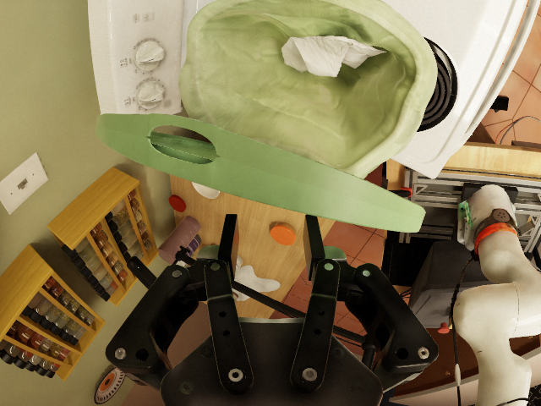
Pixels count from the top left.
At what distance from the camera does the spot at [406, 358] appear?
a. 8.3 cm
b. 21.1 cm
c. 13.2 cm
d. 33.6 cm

a

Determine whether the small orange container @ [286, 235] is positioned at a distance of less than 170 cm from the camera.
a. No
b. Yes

b

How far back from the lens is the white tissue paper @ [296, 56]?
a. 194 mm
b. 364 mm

b

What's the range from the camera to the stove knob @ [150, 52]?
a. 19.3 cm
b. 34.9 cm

b

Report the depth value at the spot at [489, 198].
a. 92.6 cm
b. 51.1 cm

b

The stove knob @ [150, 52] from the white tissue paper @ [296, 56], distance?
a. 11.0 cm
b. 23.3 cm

b

